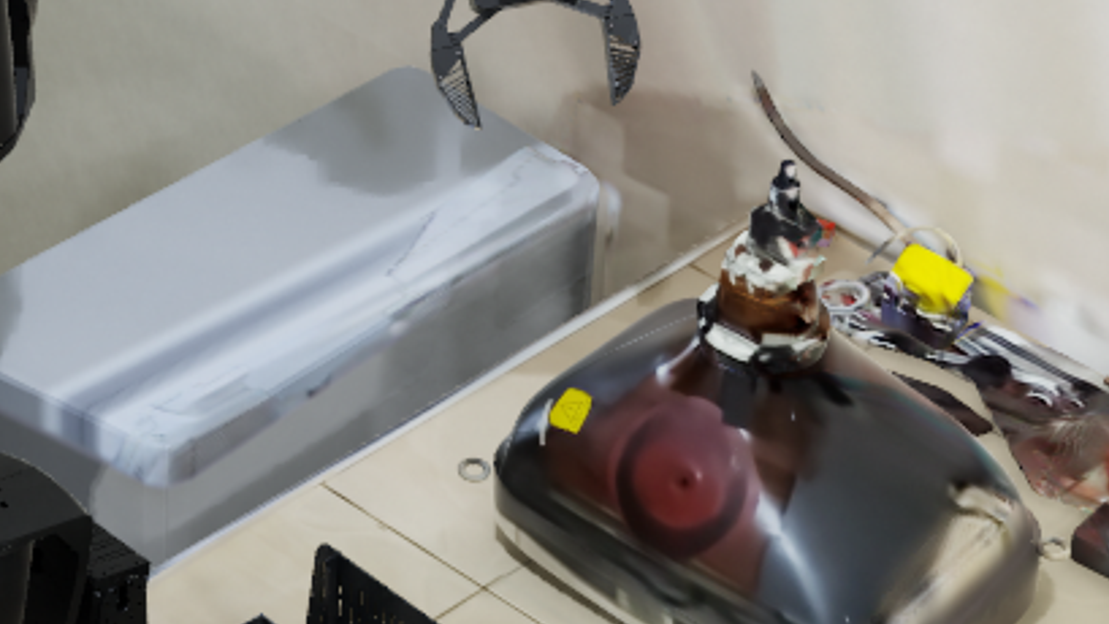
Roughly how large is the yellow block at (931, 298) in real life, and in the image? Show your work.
Physical span ≈ 6.7 cm
Edges: (887, 276), (967, 317)
Apparent span = √((967 − 887)² + (317 − 276)²) = 90 px
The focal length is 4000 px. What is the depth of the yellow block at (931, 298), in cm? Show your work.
Distance = focal length × physical span / apparent span = 4000 × 6.7 / 90 = 297.8 cm
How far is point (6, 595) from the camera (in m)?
2.191
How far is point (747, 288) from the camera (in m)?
2.622
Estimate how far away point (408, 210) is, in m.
3.209
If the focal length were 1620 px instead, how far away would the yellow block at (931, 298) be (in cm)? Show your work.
Distance = focal length × physical span / apparent span = 1620 × 6.7 / 90 = 120.6 cm
